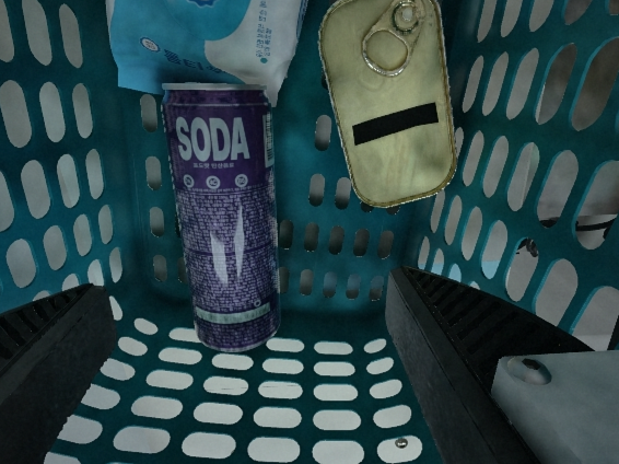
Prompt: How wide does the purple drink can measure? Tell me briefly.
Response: Something like 0.054 m.

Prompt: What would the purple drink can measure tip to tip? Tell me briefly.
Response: About 0.150 m.

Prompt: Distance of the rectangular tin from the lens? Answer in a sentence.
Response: The rectangular tin sits about 0.173 m away.

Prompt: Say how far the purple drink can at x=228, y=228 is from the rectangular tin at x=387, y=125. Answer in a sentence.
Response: It comes to 0.097 m.

